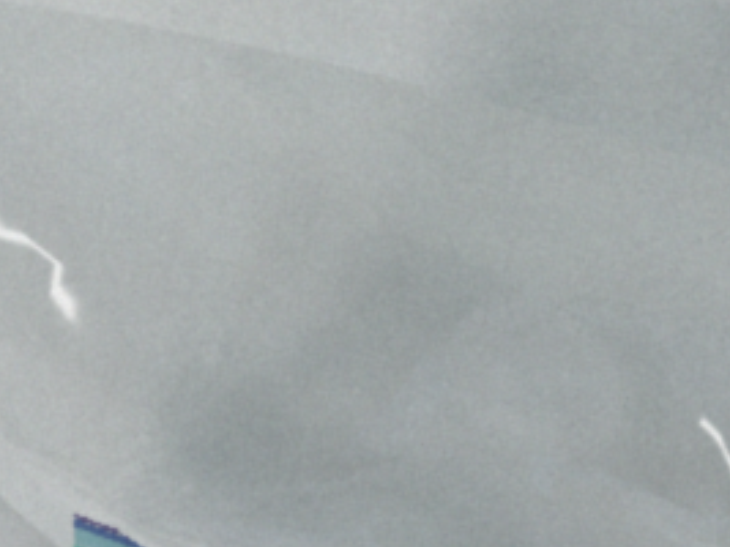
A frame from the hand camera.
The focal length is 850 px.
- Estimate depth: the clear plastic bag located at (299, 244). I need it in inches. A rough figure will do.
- 4 in
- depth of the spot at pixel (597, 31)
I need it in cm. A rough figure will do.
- 14 cm
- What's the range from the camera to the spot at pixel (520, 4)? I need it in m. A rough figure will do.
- 0.14 m
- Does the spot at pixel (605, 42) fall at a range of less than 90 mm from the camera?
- no
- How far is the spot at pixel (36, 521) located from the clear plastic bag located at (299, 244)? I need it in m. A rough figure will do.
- 0.11 m
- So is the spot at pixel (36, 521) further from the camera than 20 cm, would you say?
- no
